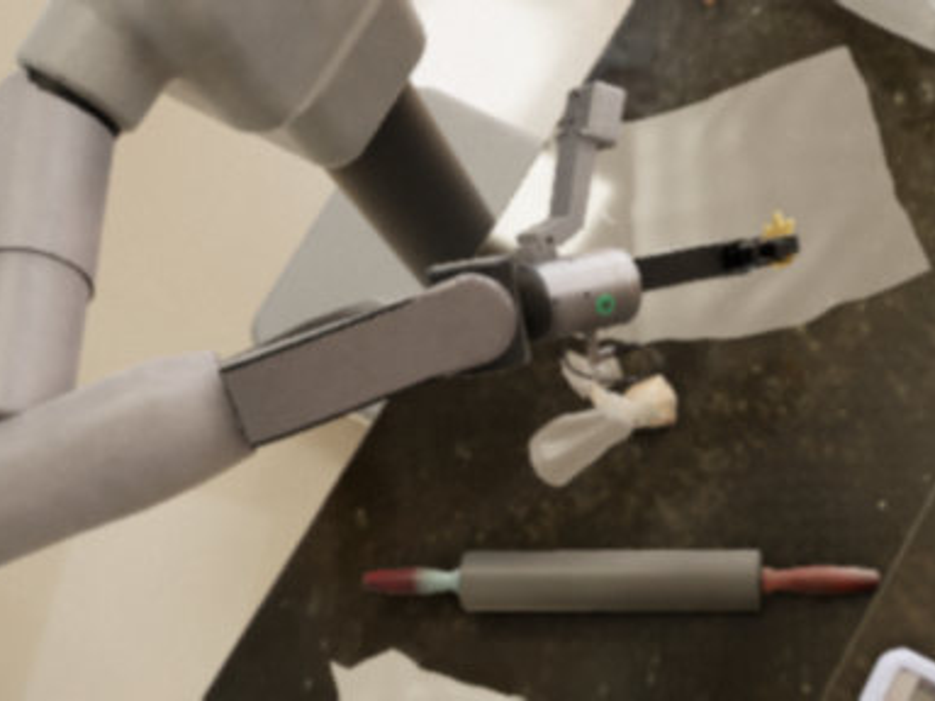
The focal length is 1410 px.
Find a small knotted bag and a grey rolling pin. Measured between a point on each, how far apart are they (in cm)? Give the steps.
Small knotted bag: pixel (609, 427), depth ≈ 125.3 cm
Grey rolling pin: pixel (709, 570), depth ≈ 117.0 cm
Difference across the image ≈ 14.2 cm
Depth difference = 125.3 - 117.0 = 8.3 cm
Total distance = sqrt(difference across the image^2 + depth difference^2) = sqrt(14.2^2 + 8.3^2) = 16.4 cm
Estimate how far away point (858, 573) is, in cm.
116.7
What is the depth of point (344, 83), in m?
1.256
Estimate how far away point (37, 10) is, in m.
2.565
